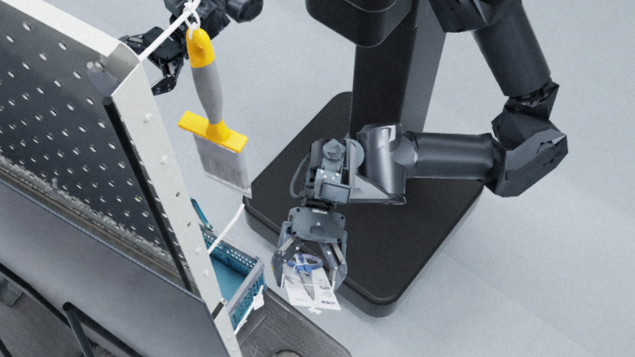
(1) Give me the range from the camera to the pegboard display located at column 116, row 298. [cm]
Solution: Around 41 cm.
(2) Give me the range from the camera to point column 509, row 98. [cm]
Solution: Around 118 cm.
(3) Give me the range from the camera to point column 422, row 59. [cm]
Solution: Around 165 cm.
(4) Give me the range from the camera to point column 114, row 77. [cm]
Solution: Around 42 cm.
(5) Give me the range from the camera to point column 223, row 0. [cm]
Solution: Around 146 cm.
